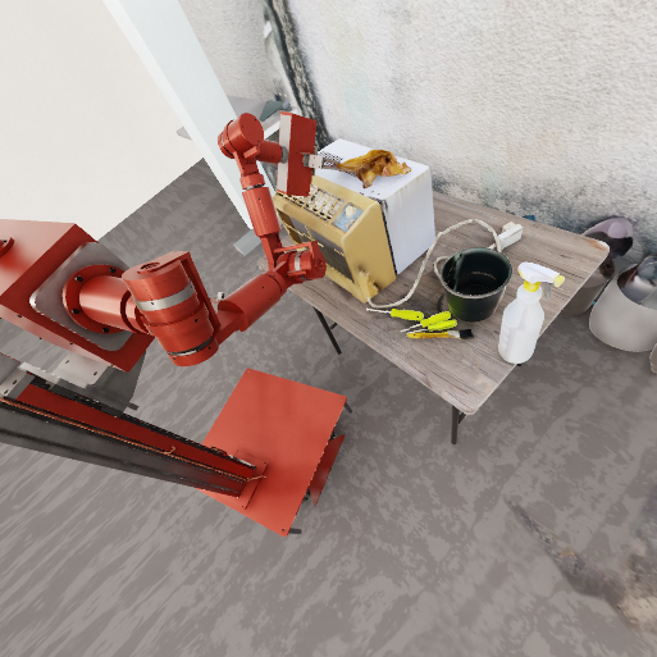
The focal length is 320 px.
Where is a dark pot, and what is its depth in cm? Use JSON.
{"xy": [488, 272], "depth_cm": 85.3}
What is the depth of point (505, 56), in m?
1.169
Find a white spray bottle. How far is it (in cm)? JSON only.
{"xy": [523, 325], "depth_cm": 65.4}
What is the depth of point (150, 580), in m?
1.447
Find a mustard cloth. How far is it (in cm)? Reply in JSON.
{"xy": [369, 164], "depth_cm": 86.7}
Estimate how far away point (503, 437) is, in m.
1.338
